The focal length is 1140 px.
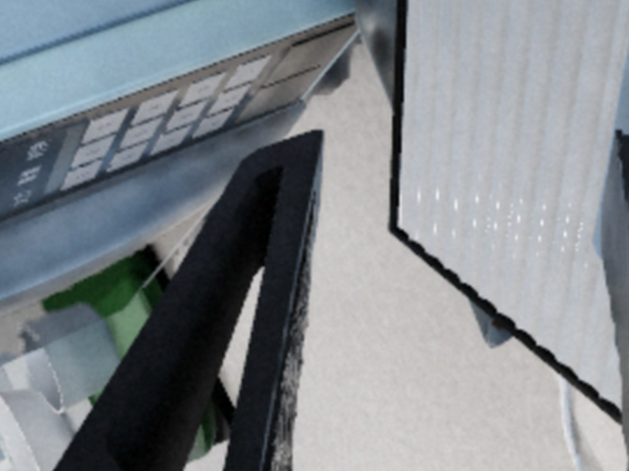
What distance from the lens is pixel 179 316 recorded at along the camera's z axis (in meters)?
0.095

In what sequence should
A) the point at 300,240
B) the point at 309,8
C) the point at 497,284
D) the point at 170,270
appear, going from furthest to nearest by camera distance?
the point at 170,270, the point at 309,8, the point at 497,284, the point at 300,240

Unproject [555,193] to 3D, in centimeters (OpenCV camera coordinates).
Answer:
(3.8, -0.7, 17.9)

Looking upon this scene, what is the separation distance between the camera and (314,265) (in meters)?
0.618

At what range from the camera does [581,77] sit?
0.163 meters

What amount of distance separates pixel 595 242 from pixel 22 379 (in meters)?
1.367

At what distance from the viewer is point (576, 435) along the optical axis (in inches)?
18.59

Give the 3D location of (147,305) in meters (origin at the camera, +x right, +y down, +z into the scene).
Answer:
(-0.118, 0.049, 0.806)

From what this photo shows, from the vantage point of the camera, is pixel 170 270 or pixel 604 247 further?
pixel 170 270

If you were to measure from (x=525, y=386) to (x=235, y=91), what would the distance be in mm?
180

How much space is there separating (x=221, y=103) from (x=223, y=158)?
49 millimetres

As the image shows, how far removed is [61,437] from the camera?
1.319 metres

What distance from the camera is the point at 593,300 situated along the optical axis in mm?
181

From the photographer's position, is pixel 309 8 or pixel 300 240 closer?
pixel 300 240

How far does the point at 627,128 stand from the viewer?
6.45 inches

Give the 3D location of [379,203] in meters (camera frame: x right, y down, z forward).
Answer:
(0.031, -0.015, 0.534)

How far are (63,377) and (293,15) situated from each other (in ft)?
1.894

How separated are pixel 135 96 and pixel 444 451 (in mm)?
282

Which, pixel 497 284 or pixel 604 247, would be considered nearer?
pixel 604 247

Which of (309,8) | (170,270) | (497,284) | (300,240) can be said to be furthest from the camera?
(170,270)

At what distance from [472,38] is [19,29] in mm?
219

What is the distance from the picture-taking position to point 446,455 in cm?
57.6

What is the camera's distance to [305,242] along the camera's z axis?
0.106 meters
